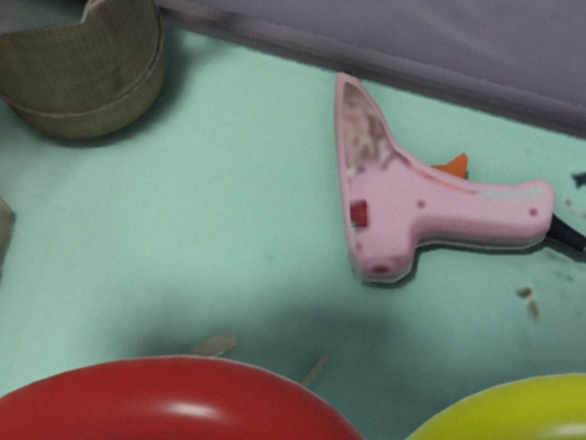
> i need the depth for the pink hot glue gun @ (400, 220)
Roughly 393 mm.
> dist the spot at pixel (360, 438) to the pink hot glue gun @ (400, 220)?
Roughly 324 mm.
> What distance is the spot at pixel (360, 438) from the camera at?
Roughly 73 mm.
